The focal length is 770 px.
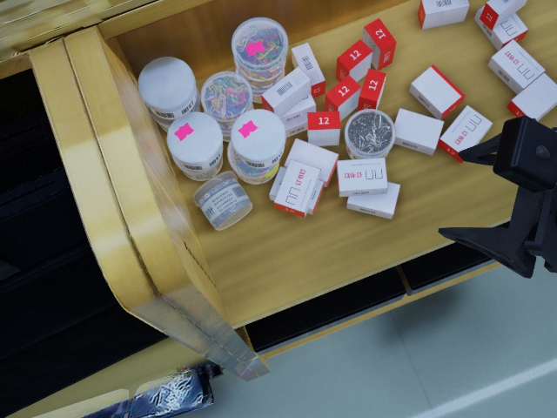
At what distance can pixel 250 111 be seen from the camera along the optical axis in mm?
810

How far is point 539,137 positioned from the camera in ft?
1.74

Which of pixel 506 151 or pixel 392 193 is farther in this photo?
pixel 392 193

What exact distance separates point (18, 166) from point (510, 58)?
0.55 metres

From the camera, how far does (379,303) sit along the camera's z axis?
1071mm

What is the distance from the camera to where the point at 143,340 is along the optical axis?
95.9cm

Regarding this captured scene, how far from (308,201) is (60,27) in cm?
34.8

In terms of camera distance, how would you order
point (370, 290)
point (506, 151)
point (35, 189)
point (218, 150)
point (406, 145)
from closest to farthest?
point (506, 151) < point (35, 189) < point (218, 150) < point (406, 145) < point (370, 290)

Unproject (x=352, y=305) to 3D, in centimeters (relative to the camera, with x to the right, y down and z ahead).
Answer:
(10.3, 13.4, 107.1)

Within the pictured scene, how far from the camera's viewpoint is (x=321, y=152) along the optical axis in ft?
2.81

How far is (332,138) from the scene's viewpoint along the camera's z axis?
33.80 inches

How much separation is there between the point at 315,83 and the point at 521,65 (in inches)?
9.26

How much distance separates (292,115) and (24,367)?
42.3 centimetres

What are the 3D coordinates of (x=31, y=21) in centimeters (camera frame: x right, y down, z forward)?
(-17.2, -13.1, 53.9)

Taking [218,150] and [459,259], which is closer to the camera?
[218,150]

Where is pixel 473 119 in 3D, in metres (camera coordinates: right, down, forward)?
(0.217, -0.099, 0.858)

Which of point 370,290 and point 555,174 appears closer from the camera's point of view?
point 555,174

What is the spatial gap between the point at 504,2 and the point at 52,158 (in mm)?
516

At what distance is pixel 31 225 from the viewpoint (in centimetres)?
71.0

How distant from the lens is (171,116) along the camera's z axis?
0.79m

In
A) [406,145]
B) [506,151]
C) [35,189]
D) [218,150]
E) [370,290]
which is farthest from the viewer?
[370,290]

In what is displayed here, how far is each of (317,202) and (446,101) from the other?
18.5 cm

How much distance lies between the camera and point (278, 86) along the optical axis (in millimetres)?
820
